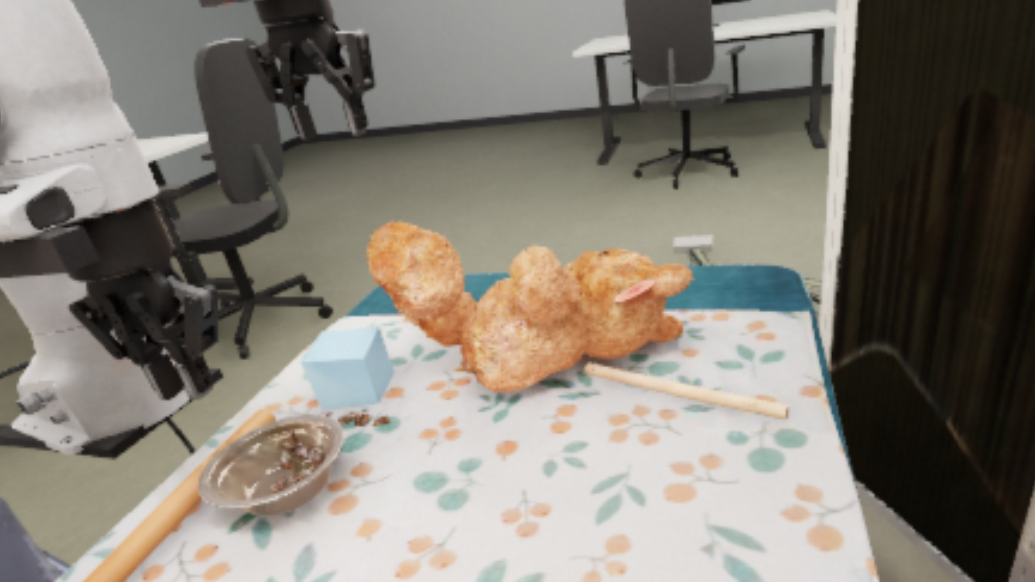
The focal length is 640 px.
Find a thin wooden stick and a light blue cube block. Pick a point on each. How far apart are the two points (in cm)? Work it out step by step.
Thin wooden stick: at (741, 403), depth ≈ 66.2 cm
Light blue cube block: at (346, 365), depth ≈ 74.1 cm
Difference in the image plane ≈ 43.7 cm
Depth difference = 74.1 - 66.2 = 7.9 cm
Total distance = sqrt(difference in the image plane^2 + depth difference^2) = sqrt(43.7^2 + 7.9^2) = 44.4 cm
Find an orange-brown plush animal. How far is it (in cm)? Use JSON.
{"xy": [530, 317], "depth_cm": 68.3}
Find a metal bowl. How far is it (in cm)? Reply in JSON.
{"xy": [228, 485], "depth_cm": 63.0}
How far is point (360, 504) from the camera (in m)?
0.617
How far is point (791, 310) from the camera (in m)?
0.845
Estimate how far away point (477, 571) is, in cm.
52.7
